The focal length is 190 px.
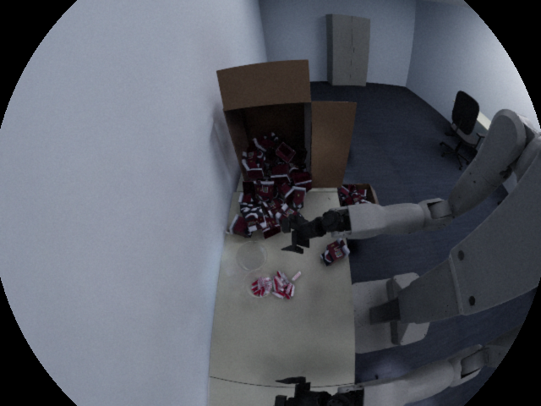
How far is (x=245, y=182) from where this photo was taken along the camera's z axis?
104.5 cm

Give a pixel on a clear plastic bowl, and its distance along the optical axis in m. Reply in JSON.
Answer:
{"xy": [245, 260], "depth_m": 0.878}

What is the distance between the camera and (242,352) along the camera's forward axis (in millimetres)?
621

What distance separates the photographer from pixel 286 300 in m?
0.743

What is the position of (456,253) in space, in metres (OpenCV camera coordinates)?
(0.467, 0.127, 0.314)

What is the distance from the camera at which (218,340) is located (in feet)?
2.155

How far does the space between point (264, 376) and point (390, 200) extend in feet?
6.409

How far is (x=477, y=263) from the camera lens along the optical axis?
23.4 centimetres

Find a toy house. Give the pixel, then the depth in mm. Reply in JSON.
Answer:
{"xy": [281, 169], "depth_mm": 991}

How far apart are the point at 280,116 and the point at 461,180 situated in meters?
0.916

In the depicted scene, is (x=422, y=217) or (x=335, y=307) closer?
(x=422, y=217)

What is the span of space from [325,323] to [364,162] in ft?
6.730

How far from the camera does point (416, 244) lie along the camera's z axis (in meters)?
1.465

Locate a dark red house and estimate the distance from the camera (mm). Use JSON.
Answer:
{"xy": [338, 253], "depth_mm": 787}

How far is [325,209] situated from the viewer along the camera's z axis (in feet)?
3.272

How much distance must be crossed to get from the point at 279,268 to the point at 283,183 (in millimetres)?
432

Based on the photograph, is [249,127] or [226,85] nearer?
[226,85]

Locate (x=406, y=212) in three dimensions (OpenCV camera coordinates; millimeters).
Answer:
(428, 31, 506)

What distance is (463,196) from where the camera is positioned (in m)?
0.378

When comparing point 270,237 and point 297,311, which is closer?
point 297,311
